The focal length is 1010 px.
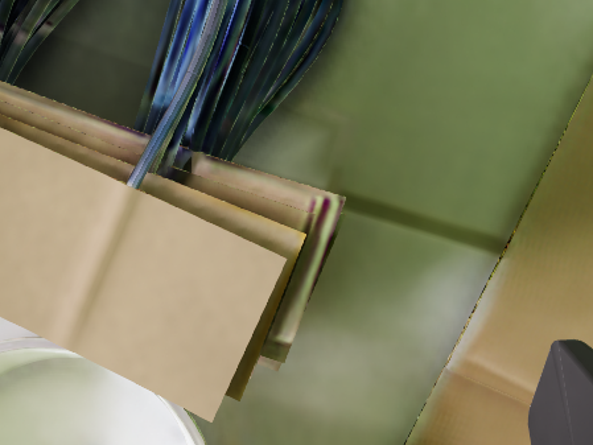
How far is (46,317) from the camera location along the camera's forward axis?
251 mm

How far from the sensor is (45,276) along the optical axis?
9.85 inches

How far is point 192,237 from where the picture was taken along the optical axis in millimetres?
248

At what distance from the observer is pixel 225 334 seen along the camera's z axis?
24.7cm

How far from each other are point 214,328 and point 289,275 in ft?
0.074

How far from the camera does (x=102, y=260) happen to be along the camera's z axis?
0.814 feet

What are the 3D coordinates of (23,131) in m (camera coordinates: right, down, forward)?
(-0.069, -0.023, 0.251)

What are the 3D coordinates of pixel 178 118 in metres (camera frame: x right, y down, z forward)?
(-0.029, -0.026, 0.250)

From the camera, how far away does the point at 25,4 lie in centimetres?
33.2

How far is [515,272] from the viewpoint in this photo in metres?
0.339

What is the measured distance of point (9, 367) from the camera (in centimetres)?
32.9

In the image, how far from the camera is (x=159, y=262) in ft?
0.815

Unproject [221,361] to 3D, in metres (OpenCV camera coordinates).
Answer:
(-0.019, 0.034, 0.247)
